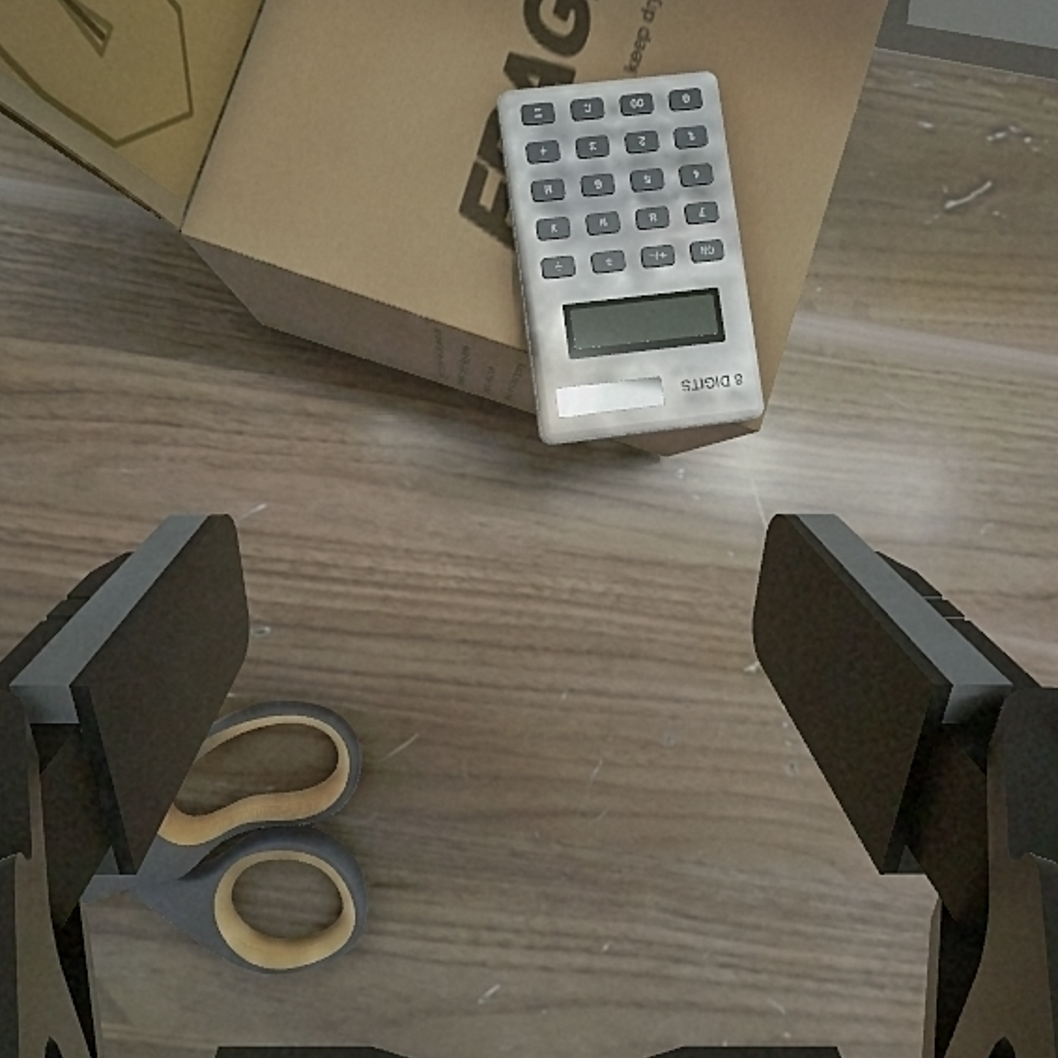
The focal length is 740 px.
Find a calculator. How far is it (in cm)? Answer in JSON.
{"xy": [640, 159], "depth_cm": 17.9}
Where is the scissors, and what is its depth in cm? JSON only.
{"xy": [200, 892], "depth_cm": 24.2}
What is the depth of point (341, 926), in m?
0.246
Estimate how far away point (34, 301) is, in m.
0.265
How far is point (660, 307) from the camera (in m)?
0.177
